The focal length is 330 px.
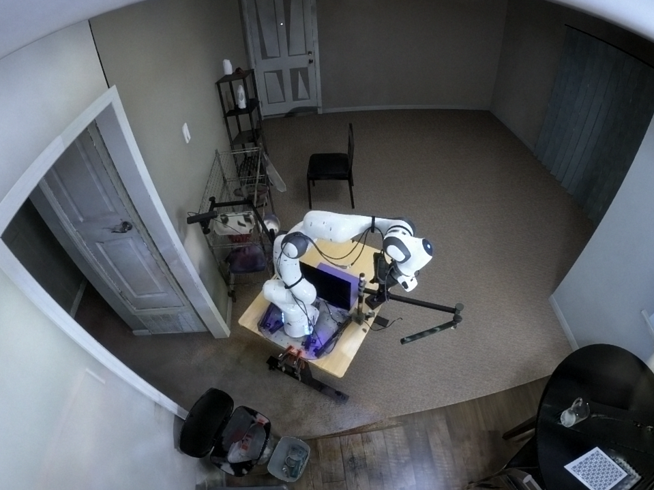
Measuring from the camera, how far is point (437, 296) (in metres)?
2.780

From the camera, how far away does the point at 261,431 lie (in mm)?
1808

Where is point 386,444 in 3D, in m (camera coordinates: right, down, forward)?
(0.406, 1.378, 1.956)

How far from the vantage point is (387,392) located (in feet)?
7.283

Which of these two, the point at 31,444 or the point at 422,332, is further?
the point at 422,332

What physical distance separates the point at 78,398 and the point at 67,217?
4.378ft

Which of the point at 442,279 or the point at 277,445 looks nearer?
the point at 277,445

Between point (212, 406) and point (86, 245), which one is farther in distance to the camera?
point (86, 245)

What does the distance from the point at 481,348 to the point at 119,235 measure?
2.779m

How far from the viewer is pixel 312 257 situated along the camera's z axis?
216.7 cm

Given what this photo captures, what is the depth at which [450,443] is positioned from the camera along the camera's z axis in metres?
1.905

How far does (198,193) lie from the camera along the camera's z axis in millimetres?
2269

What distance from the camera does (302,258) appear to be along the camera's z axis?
2166 mm

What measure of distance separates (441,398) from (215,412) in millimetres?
1589

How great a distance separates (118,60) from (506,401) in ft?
10.591

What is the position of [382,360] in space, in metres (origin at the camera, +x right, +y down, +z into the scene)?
(0.425, 0.889, 2.407)

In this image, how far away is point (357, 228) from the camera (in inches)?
48.61
